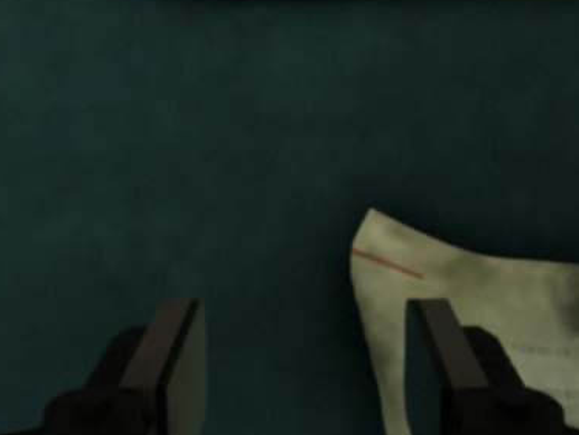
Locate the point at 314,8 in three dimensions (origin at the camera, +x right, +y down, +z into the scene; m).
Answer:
(0.007, -0.059, 0.243)

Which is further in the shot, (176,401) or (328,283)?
(328,283)

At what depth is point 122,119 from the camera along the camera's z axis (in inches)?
9.60

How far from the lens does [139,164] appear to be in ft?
0.807

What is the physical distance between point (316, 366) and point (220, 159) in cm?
6.6

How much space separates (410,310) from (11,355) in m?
0.144

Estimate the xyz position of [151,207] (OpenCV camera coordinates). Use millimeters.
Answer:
(-39, -3, 248)

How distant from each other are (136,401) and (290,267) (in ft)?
0.464

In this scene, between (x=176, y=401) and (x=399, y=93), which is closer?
(x=176, y=401)

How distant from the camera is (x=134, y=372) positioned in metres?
0.124

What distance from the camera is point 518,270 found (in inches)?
9.58

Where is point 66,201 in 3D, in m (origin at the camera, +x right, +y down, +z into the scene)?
(-0.062, -0.005, 0.246)

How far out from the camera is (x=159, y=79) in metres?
0.243

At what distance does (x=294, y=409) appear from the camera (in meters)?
0.260

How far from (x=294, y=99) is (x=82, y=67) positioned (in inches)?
2.34

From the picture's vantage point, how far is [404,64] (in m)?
0.247

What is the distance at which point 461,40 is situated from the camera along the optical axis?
0.247m

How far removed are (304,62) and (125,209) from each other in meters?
0.065

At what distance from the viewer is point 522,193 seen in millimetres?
255

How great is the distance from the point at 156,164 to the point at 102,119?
1.9 centimetres
